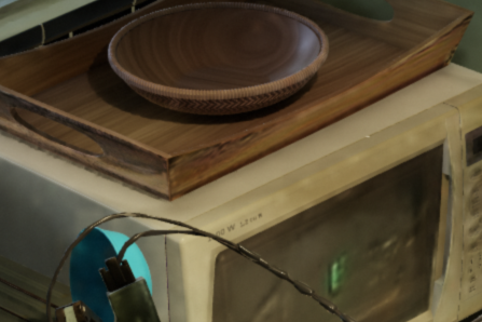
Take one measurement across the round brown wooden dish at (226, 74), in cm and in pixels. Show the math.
Real span ≈ 24.5 cm
Edges: (109, 58), (325, 58)
Apparent span = 325 - 109 = 216 px
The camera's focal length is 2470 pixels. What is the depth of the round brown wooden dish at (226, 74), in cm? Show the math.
Depth = focal length × real span / apparent span = 2470 × 24.5 / 216 = 280.2 cm
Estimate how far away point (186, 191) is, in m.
2.627
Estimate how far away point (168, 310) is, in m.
2.609
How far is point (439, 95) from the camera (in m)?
2.824
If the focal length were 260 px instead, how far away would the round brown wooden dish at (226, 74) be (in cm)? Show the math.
Depth = focal length × real span / apparent span = 260 × 24.5 / 216 = 29.5 cm
